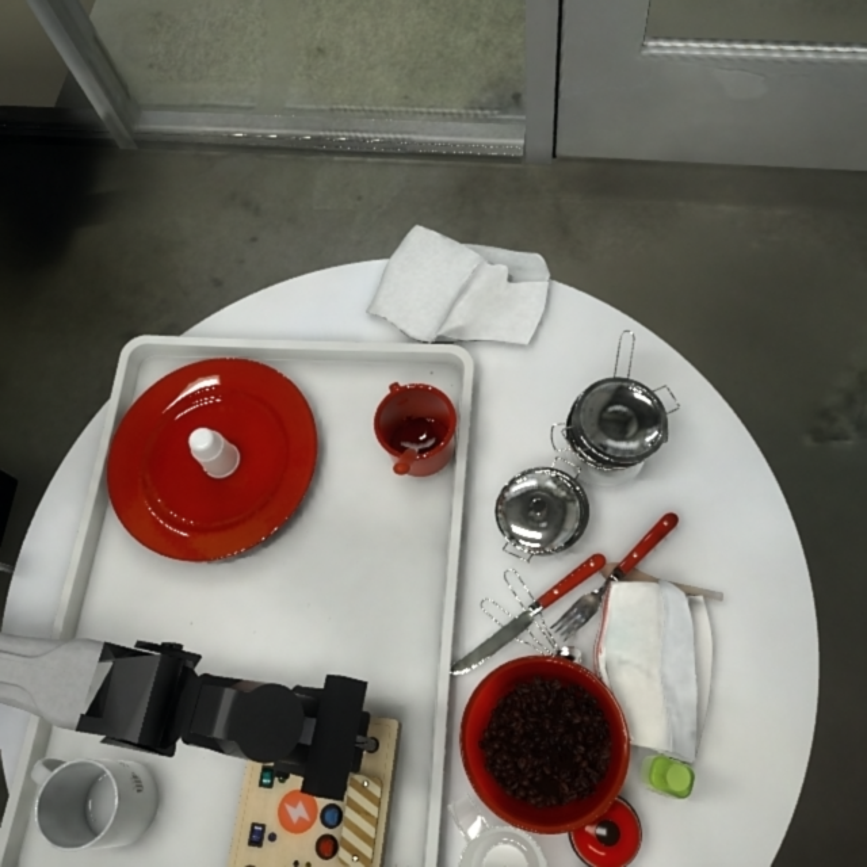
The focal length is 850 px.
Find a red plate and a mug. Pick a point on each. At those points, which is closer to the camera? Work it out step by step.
Red plate: at (180, 524), depth ≈ 99.0 cm
Mug: at (94, 795), depth ≈ 88.6 cm
Compare the depths: 88.6 < 99.0
Answer: mug
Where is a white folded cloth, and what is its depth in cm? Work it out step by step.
Location: (416, 281)
Edge pixels: (382, 274), (543, 313)
Apparent size = sqrt((543 - 382)^2 + (313 - 274)^2) = 166 px
True size ≈ 21.2 cm
Depth = focal length * true size / apparent size = 850 * 21.2 / 166 = 108.6 cm
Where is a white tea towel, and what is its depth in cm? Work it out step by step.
Location: (650, 652)
Edge pixels: (644, 747), (660, 579)
Apparent size = sqrt((660 - 644)^2 + (747 - 579)^2) = 169 px
True size ≈ 16.8 cm
Depth = focal length * true size / apparent size = 850 * 16.8 / 169 = 84.5 cm
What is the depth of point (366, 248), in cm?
201.8
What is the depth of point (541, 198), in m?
2.022
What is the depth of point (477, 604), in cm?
93.2
